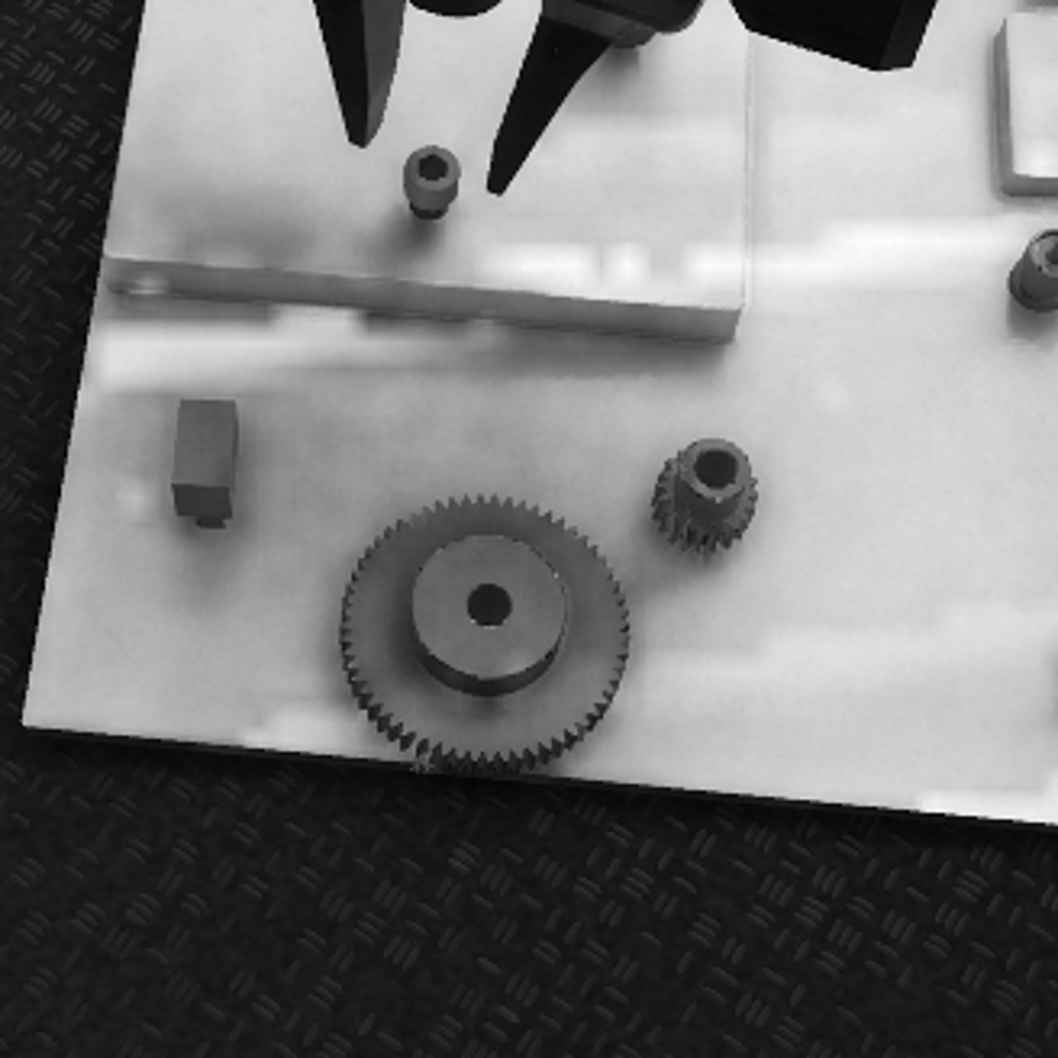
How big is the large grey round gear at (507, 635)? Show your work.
Physical size ≈ 6.3 cm
Edges: (338, 635), (628, 635)
Size in pixels = 628 - 338 = 290 px
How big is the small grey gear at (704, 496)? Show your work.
Physical size ≈ 2.3 cm
Edges: (704, 439), (704, 544)
Size in pixels = 544 - 439 = 105 px
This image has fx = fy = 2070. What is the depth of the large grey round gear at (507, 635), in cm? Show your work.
Depth = focal length × physical size / size in pixels = 2070 × 6.3 / 290 = 45.0 cm
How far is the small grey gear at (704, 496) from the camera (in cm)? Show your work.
Depth = focal length × physical size / size in pixels = 2070 × 2.3 / 105 = 45.3 cm
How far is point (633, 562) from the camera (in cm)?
46.6
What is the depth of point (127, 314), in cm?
49.3
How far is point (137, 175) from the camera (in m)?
0.49
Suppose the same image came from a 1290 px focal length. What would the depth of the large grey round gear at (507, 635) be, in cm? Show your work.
Depth = focal length × physical size / size in pixels = 1290 × 6.3 / 290 = 28.0 cm
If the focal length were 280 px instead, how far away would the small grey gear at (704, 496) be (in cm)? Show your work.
Depth = focal length × physical size / size in pixels = 280 × 2.3 / 105 = 6.1 cm
